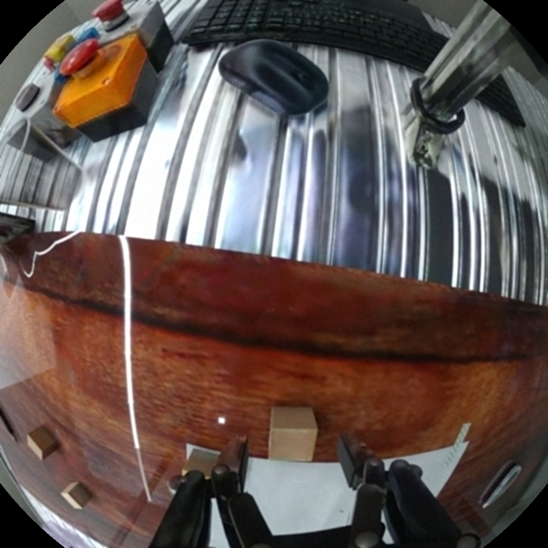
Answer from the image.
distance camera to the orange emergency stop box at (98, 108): 4.7 inches
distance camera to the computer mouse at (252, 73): 5.3 inches
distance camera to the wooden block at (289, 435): 5.0 inches
